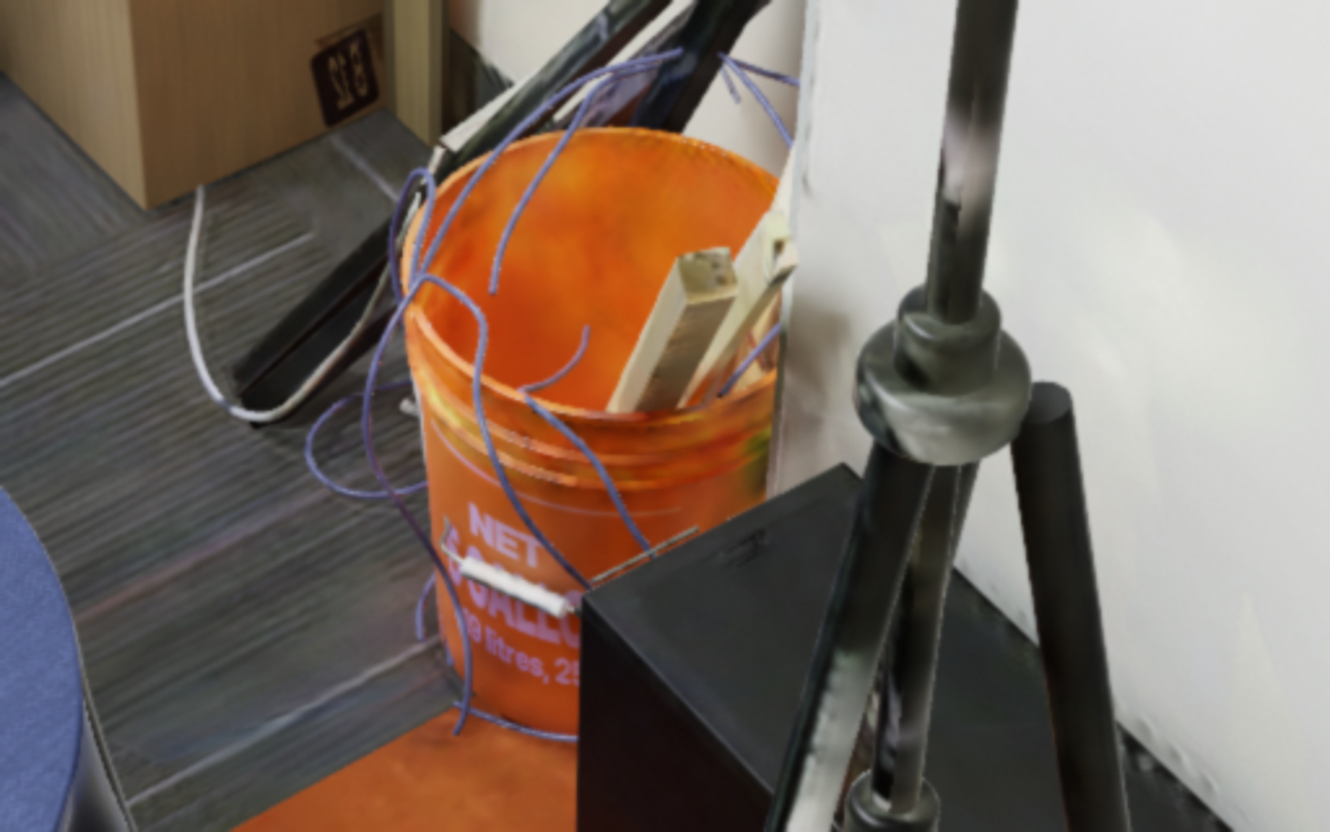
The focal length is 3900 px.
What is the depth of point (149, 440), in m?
3.162
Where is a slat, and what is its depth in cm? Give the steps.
Pixel: (658, 380)
Endpoints: (647, 320), (709, 348)
Size in pixels = sqrt((709 - 647)**2 + (348 - 320)**2) = 68 px
True size ~ 4.4 cm
Depth = focal length * true size / size in pixels = 3900 * 4.4 / 68 = 252.4 cm
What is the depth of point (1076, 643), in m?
1.639
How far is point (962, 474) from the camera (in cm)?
165.3
